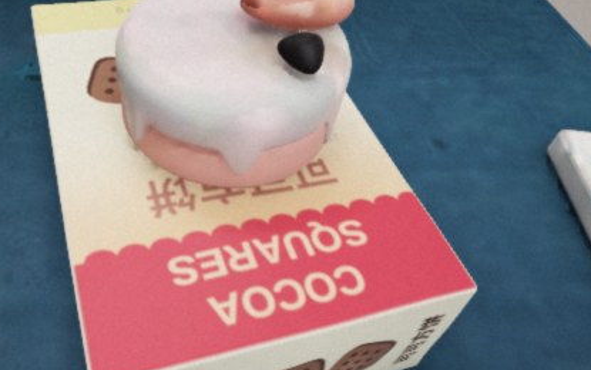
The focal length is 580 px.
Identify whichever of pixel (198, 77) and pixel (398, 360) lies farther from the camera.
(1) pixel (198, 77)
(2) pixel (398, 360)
(2) pixel (398, 360)

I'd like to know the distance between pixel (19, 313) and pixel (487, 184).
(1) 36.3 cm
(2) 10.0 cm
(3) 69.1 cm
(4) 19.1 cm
(4) 19.1 cm

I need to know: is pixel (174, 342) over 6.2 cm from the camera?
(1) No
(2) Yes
(2) Yes

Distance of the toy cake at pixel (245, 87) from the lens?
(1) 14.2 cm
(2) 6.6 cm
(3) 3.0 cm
(1) 14.2 cm

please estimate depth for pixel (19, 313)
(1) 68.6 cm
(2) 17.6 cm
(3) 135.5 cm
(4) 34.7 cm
(2) 17.6 cm

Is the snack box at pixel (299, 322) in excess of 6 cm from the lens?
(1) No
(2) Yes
(2) Yes

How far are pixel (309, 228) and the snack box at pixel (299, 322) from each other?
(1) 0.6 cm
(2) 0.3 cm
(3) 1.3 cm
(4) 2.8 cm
(4) 2.8 cm

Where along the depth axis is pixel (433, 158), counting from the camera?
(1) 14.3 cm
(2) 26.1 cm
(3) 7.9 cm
(2) 26.1 cm

